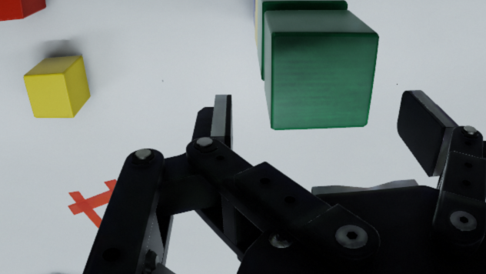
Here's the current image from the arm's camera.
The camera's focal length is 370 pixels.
I need the width of the green cube near x=317, y=64. Measure in centimetres. Digits only. -> 5.5
How far does the camera sit from the green cube near x=317, y=64, in centimetres? Digits only. -> 16.3
